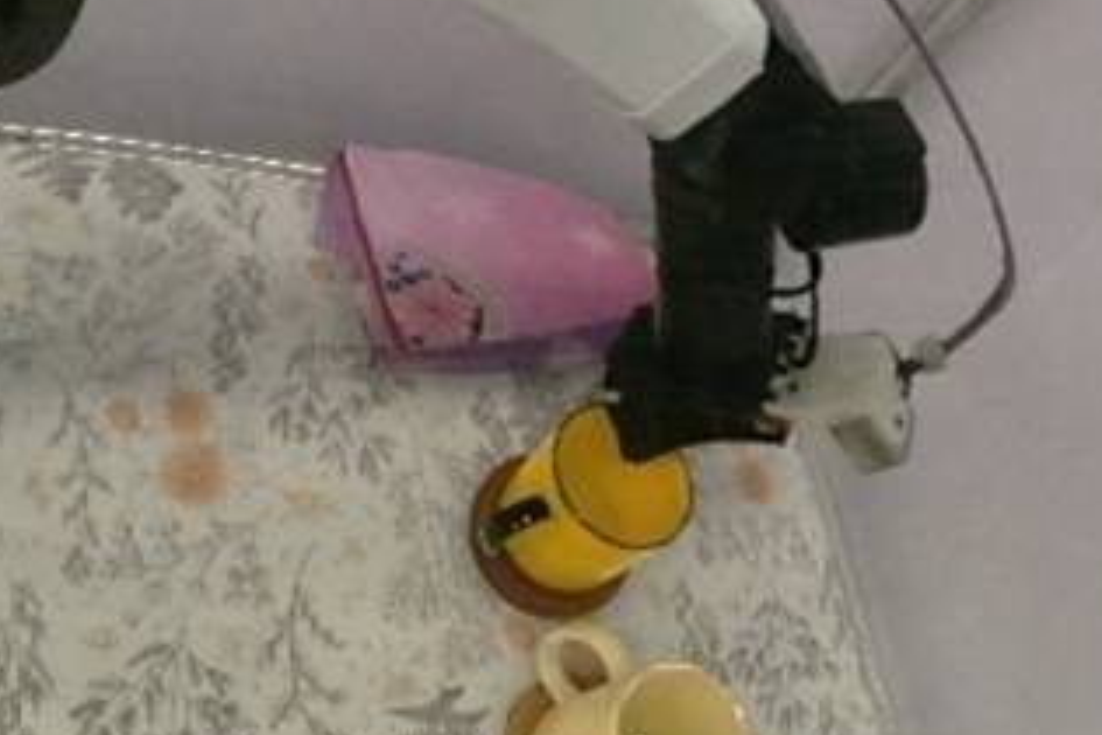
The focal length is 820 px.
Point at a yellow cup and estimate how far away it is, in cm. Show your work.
Location: (589, 540)
Edges: (523, 465), (657, 547)
Apparent span = √((657 − 523)² + (547 − 465)²) = 157 px
True span ≈ 8.8 cm
Depth = focal length × true span ÷ apparent span = 820 × 8.8 ÷ 157 = 46.0 cm
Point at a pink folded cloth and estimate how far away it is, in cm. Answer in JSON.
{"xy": [446, 236], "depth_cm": 53.8}
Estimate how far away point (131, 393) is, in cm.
42.2
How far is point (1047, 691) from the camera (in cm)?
47.7
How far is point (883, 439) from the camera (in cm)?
36.5
